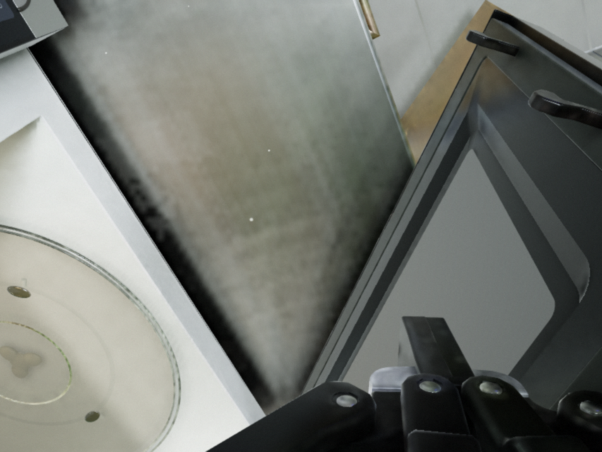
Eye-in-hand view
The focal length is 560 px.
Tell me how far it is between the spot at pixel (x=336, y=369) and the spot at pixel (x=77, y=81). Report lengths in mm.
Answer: 269 mm
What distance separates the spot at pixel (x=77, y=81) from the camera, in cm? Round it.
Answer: 38 cm
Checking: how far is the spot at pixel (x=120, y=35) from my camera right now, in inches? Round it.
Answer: 14 in
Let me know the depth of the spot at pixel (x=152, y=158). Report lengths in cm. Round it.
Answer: 40 cm
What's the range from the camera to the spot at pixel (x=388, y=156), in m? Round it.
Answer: 0.39 m
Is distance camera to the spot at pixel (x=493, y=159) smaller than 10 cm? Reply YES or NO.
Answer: NO
